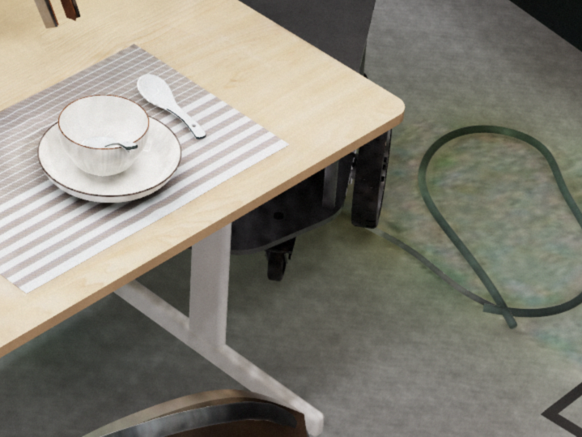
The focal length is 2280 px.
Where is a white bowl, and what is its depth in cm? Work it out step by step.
Pixel: (103, 119)
Edges: (59, 135), (148, 135)
Size in the image = 148 - 59 = 89 px
Actual size ~ 11.1 cm
Depth = focal length * actual size / size in the image = 2280 * 11.1 / 89 = 284.4 cm
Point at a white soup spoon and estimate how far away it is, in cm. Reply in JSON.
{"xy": [156, 87], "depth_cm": 303.7}
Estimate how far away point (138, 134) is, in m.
2.90
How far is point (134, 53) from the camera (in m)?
3.11
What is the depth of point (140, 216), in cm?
283.3
